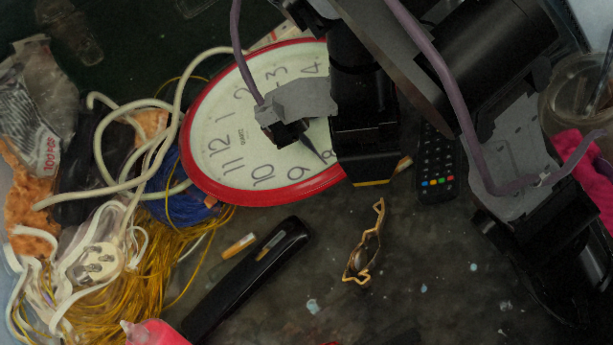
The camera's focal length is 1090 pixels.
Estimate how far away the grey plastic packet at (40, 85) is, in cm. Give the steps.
Real span: about 17.4 cm
Edges: (40, 34), (40, 178)
Span in pixels = 178 - 34 = 144 px
Depth = focal length * real span / span in pixels = 1090 * 17.4 / 144 = 131.7 cm
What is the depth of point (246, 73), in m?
0.998
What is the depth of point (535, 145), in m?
0.794
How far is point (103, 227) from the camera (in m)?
1.319
